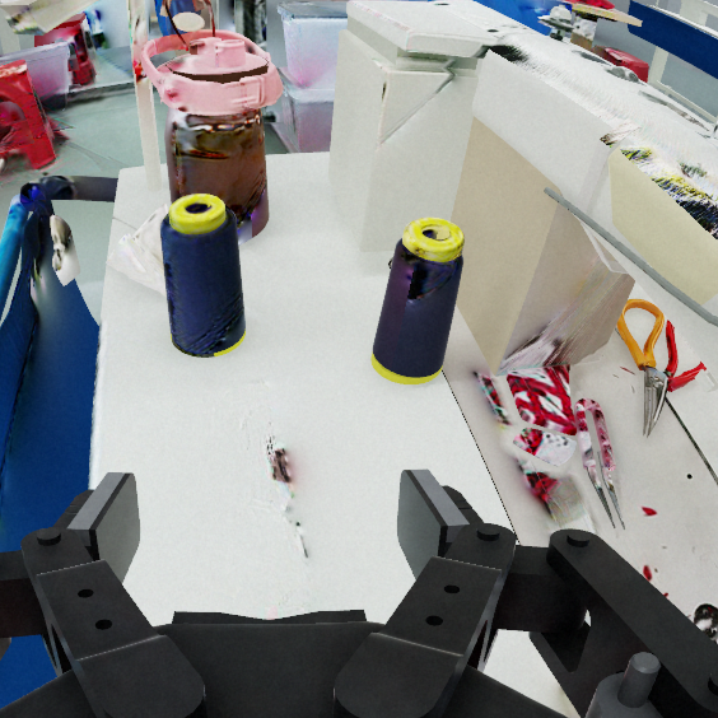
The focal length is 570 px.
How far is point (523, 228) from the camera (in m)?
0.32
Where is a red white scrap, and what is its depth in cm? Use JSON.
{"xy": [549, 387], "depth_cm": 36.9}
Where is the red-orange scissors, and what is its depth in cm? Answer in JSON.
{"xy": [668, 383], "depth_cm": 37.2}
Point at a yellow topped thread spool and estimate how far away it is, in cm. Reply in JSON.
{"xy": [442, 243], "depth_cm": 30.4}
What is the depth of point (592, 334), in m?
0.37
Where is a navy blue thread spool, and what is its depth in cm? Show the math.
Pixel: (204, 304)
Opposite edges: (164, 279), (240, 272)
Span in pixels = sqrt((240 - 164)^2 + (279 - 272)^2) = 76 px
Actual span: about 4.9 cm
Depth = focal length * actual span / span in pixels = 570 * 4.9 / 76 = 36.8 cm
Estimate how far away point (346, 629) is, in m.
0.08
